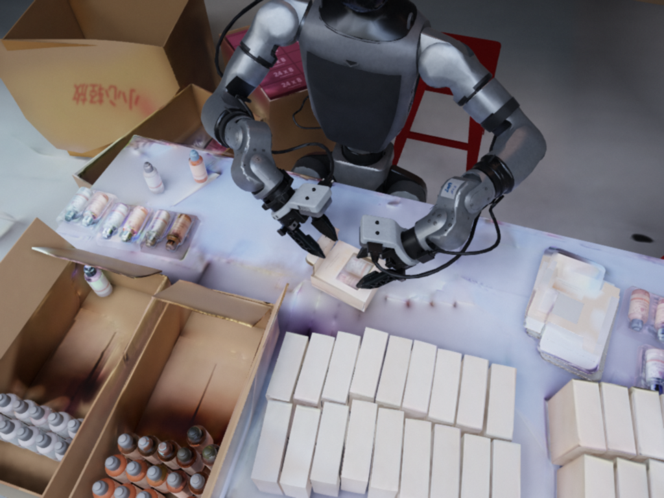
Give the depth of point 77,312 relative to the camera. Maybe 873 millimetres.
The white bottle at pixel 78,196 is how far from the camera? It's roughly 987 millimetres from the lens.
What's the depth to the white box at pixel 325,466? Maybe 645 millimetres.
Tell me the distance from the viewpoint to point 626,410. It's about 670 millimetres away.
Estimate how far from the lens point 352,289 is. It's about 858 millimetres away.
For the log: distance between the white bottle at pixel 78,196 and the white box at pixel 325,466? approx 705 millimetres
